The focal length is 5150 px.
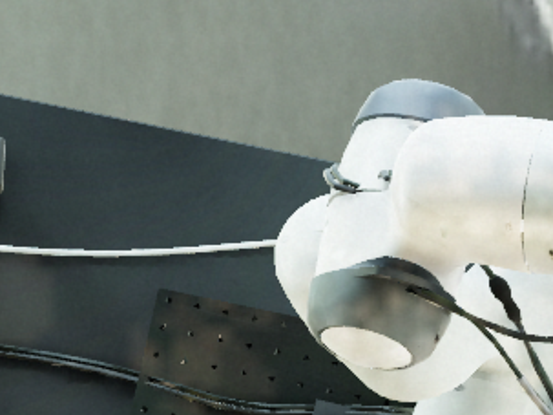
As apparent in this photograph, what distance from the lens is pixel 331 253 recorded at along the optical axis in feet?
12.300

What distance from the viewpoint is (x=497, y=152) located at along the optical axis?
143.57 inches

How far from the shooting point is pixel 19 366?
446.2cm

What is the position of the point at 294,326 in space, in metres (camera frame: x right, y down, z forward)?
(0.016, 0.103, 4.472)

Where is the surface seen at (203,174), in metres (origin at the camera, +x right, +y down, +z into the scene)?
(-0.064, -0.029, 4.531)

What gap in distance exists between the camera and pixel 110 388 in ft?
14.628

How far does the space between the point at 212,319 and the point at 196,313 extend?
0.049 feet

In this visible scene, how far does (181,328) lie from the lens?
4467 mm

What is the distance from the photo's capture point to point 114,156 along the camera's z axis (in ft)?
14.872

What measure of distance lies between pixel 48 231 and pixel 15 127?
4.00 inches

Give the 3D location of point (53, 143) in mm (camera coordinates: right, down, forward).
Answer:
(-196, -56, 4535)

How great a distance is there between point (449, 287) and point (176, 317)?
0.754 meters

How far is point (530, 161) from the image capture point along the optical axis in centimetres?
363.8

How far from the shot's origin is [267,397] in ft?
14.595

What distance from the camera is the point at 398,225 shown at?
3.705 metres
